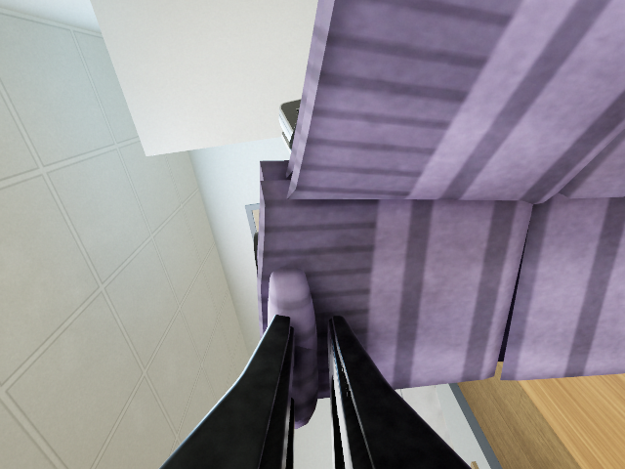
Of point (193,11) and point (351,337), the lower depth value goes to point (351,337).
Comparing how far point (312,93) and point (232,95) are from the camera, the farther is point (232,95).
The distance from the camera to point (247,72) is 1.34 m.
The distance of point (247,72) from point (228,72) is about 0.08 m.
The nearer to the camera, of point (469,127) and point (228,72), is point (469,127).
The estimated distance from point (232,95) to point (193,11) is 0.32 m.
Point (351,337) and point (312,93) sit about 0.06 m from each other.
